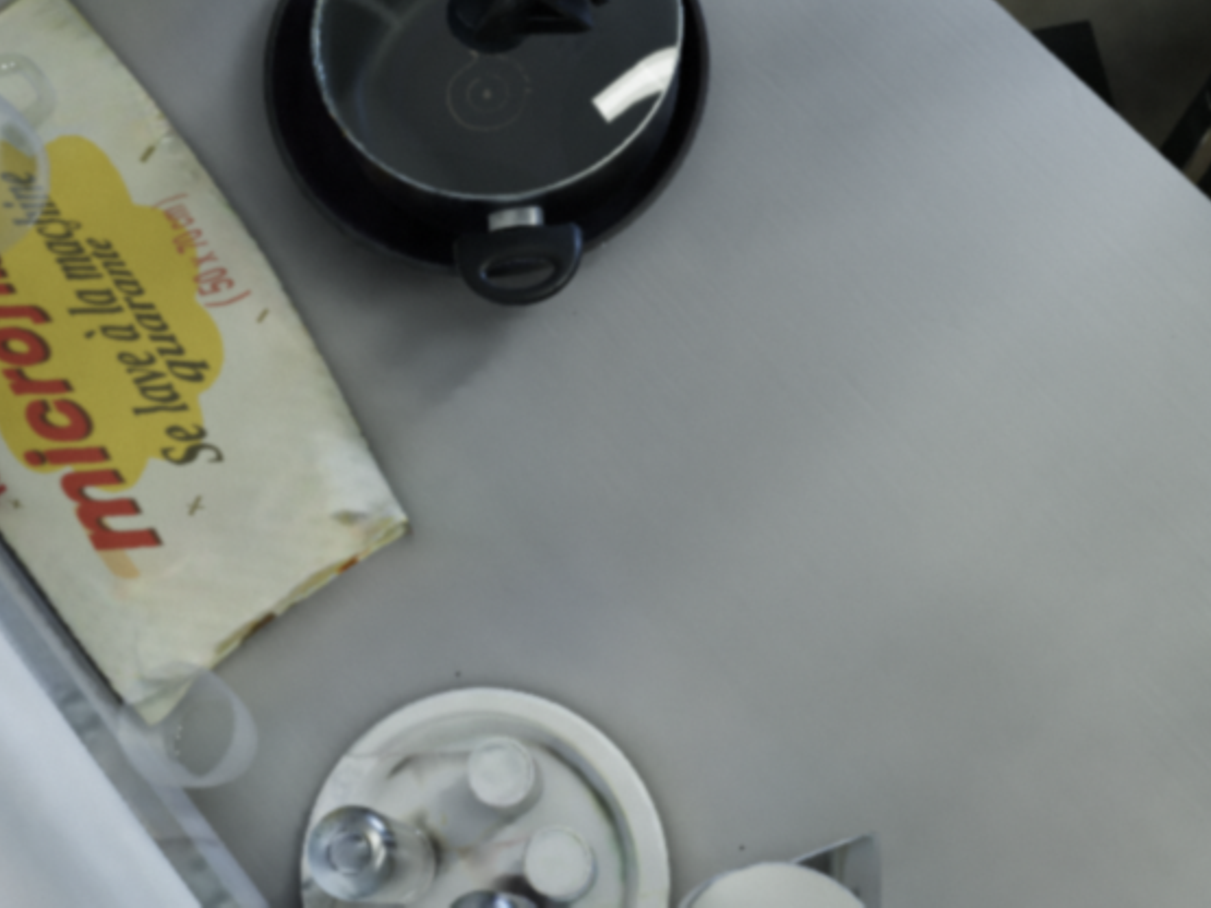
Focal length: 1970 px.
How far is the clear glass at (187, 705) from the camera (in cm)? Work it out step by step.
Actual size ~ 7.6 cm
Opposite edges: (187, 661), (187, 787)
Apparent size = 787 - 661 = 126 px
Depth = focal length * actual size / apparent size = 1970 * 7.6 / 126 = 118.8 cm
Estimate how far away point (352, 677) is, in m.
1.308
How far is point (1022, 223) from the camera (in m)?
1.348
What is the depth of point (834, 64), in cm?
140.1
